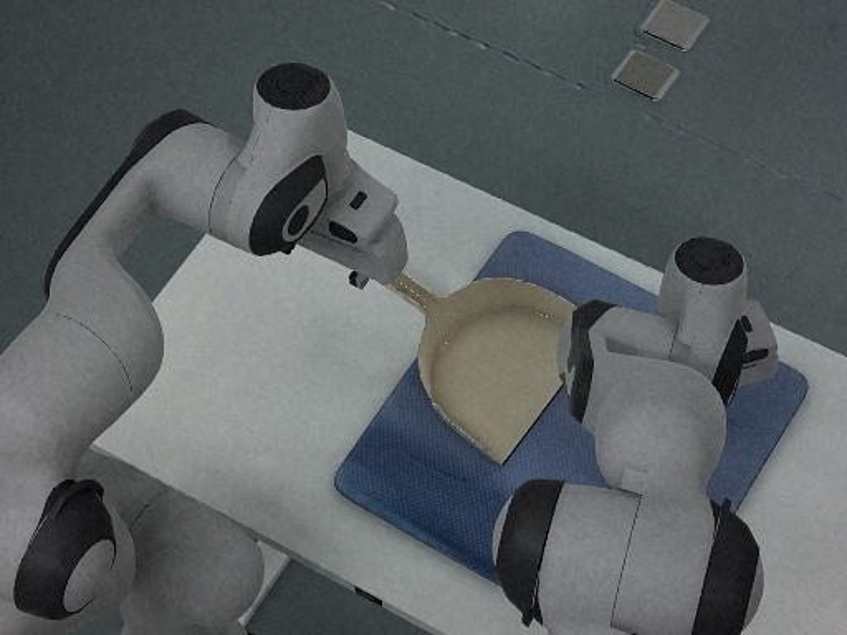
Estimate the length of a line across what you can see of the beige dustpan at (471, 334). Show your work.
Physical span ~ 17.8 cm
Opposite edges: (427, 394), (513, 279)
Span in pixels = sqrt((513 - 427)**2 + (394 - 279)**2) = 144 px
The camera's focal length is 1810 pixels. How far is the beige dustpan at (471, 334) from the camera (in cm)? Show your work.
Distance = focal length * physical span / span in pixels = 1810 * 17.8 / 144 = 223.7 cm
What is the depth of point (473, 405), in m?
2.170
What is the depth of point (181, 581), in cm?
176.8
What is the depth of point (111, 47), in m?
3.471
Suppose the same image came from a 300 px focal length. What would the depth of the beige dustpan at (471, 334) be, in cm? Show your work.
Distance = focal length * physical span / span in pixels = 300 * 17.8 / 144 = 37.1 cm
